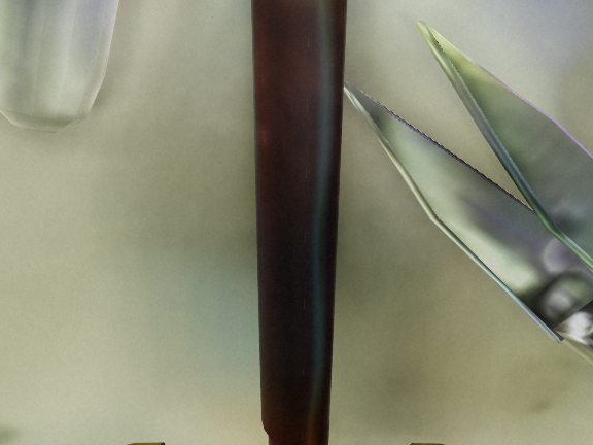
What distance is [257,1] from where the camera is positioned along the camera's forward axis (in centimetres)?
7.7

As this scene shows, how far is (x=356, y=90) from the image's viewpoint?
8.2 centimetres

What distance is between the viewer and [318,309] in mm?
92

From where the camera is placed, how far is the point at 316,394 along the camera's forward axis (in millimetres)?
99

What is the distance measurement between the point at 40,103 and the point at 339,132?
0.04 m

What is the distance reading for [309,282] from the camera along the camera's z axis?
9.0cm

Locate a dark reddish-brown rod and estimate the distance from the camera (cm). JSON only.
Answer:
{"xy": [291, 117], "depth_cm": 7.9}

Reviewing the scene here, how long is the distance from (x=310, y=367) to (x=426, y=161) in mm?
35

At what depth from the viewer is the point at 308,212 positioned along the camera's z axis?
8.5 cm

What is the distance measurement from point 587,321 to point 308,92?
0.172 ft

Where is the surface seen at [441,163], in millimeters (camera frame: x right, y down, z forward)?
(19, -8, 86)

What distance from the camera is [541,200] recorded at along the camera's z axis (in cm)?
8.6

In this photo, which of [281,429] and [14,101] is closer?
[14,101]

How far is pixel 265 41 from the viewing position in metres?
0.08

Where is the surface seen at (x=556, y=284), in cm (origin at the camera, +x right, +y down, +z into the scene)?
(3.7, 0.9, 9.5)

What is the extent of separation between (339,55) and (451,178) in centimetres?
2.4

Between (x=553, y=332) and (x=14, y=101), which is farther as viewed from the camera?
(x=553, y=332)
